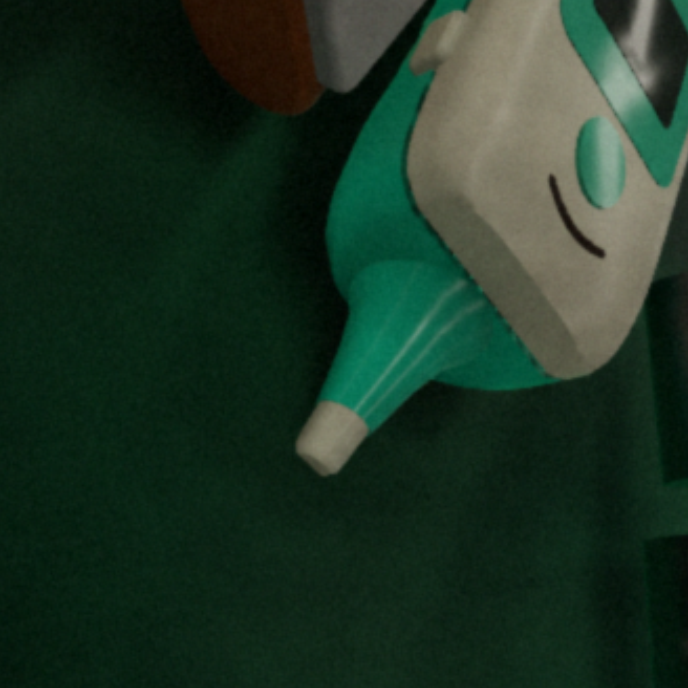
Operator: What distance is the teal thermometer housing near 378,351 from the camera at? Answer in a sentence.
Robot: The z-distance from the camera to the teal thermometer housing near 378,351 is 0.132 m.
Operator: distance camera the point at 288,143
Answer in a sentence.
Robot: Along the camera's viewing axis, the point at 288,143 is 0.141 m out.
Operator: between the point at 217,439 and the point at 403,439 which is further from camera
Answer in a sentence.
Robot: Seen from the camera, of the point at 217,439 and the point at 403,439 the further one is the point at 403,439.
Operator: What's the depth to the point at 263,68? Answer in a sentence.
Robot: Judging by eye, the point at 263,68 is 0.126 m from the camera.
